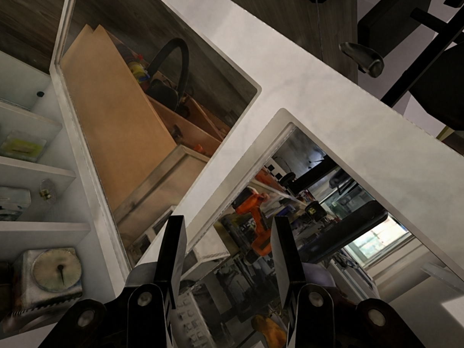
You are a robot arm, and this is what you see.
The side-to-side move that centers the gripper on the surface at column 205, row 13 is 30 mm to the left.
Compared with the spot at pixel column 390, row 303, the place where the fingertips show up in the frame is higher.
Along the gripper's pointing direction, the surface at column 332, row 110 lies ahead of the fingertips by 120 mm.
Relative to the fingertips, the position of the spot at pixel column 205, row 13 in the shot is higher.
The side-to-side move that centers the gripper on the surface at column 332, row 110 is 98 mm to the right.
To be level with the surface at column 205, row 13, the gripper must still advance 315 mm.
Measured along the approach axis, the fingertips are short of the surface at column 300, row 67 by 167 mm.
